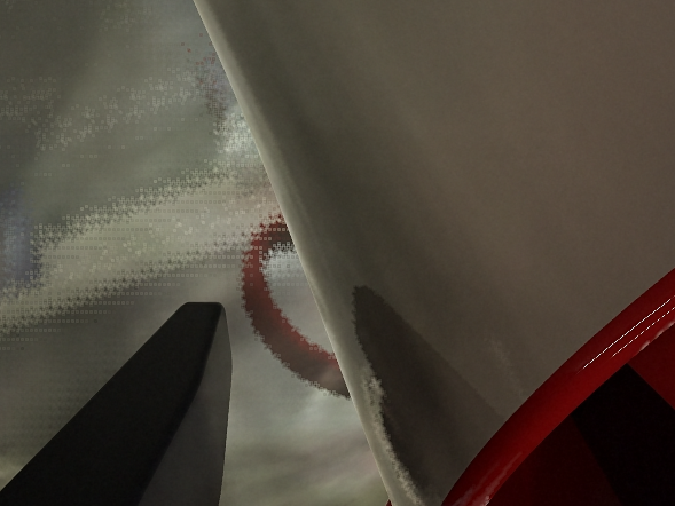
For pixel (336,310) and pixel (248,294), which is farther from the camera? Reply in plain English.
Pixel (248,294), it's more distant.

Tell me the distance between the camera and pixel (210,387). Report lengths in mm. Reply in plain English.
It's roughly 87 mm from the lens.

Say which is nearer to the lens: pixel (253,123) or pixel (96,200). Reply in plain English.
Pixel (253,123), I think.

